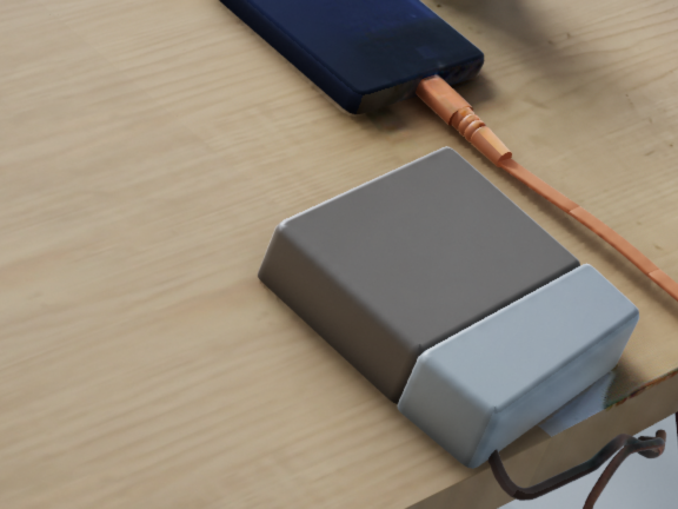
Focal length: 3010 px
* **deeper object, the orange cord at (466,124) vs point (165,330):** orange cord at (466,124)
* **estimated 3D distance, the grey block at (491,297) to point (349,285) (millimeters):** 49
* **the grey block at (491,297) z distance from camera (millimeters):** 948
